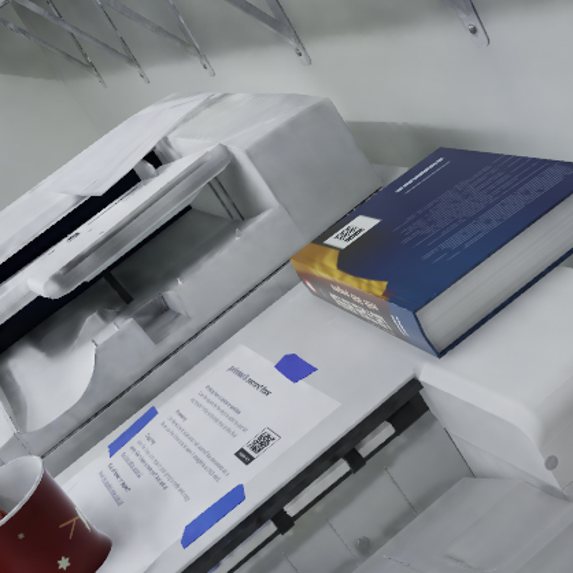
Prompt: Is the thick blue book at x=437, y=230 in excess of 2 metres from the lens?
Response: No

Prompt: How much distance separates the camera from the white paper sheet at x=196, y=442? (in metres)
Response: In camera coordinates, the white paper sheet at x=196, y=442 has a depth of 0.820 metres.

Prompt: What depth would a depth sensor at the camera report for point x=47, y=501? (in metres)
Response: Point x=47, y=501 has a depth from the camera of 0.694 metres.

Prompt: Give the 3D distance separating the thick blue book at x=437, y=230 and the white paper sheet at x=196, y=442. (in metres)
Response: A string stretched from the thick blue book at x=437, y=230 to the white paper sheet at x=196, y=442 would measure 0.266 metres.

